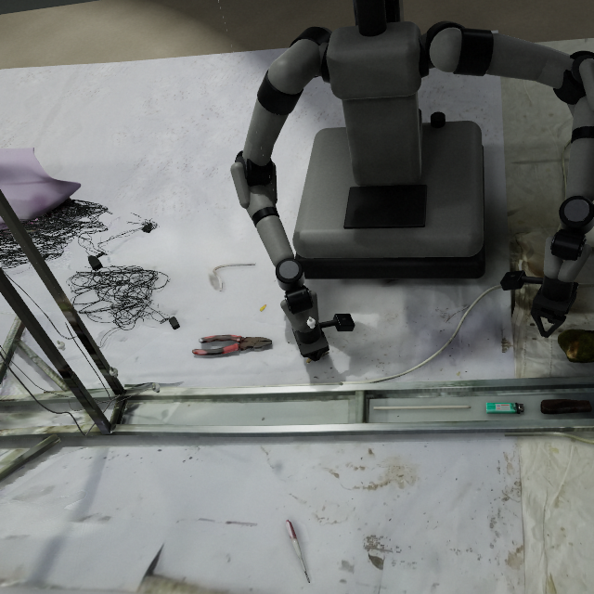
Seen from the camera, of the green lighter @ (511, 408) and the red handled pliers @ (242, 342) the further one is the red handled pliers.
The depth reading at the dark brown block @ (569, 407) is 1.49 m.
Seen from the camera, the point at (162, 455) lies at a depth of 1.63 m.
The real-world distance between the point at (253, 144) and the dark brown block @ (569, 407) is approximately 0.91 m.
